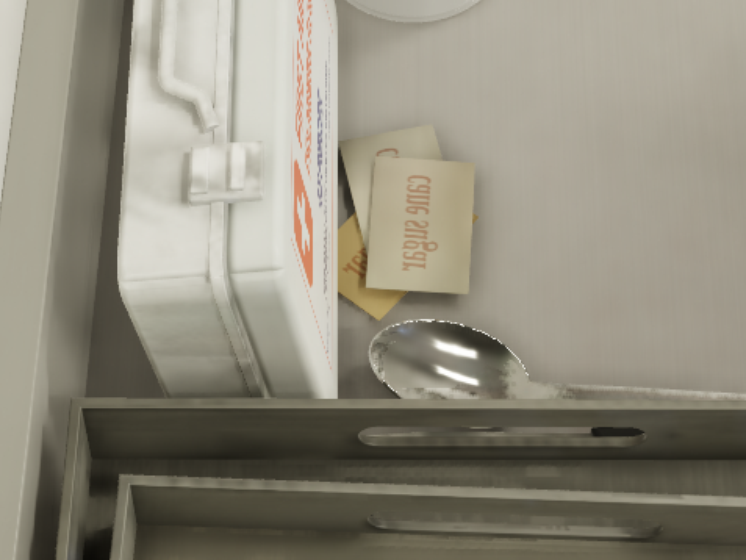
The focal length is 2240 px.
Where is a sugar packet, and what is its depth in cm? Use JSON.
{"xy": [415, 197], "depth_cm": 87.0}
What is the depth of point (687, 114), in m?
0.907
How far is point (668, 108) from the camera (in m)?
0.909
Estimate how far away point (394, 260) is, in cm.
85.4
